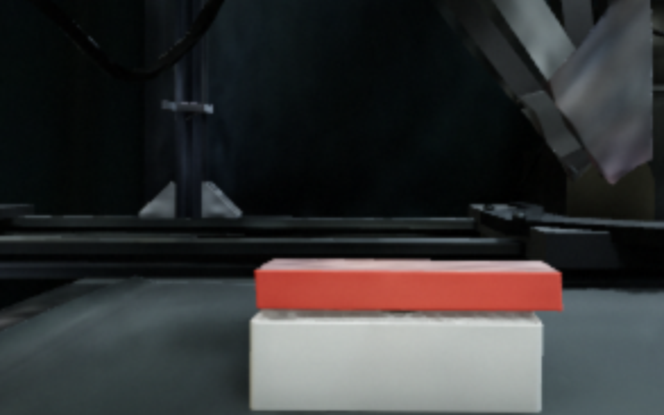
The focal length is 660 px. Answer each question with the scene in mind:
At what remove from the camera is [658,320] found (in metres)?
0.246

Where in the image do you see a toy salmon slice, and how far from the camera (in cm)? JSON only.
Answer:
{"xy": [304, 293], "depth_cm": 16.3}

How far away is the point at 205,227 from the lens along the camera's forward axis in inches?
21.34

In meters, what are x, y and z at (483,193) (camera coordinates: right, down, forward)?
(0.137, -0.013, 0.579)

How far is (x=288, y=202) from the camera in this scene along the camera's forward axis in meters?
0.552

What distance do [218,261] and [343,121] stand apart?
0.216 meters

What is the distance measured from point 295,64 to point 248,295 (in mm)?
283

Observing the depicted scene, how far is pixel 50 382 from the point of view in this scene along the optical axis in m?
0.188

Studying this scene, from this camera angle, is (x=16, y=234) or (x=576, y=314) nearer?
(x=576, y=314)

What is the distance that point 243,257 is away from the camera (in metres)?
0.371

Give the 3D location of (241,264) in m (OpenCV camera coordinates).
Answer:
(-0.047, 0.031, 0.370)

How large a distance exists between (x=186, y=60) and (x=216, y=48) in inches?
1.39

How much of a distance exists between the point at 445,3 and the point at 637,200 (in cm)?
20.4

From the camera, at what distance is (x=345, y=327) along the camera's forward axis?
15.8cm

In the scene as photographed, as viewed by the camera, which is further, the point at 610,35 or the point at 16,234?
the point at 16,234

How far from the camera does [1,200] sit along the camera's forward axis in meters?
0.607

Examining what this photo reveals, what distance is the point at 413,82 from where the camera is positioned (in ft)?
1.808
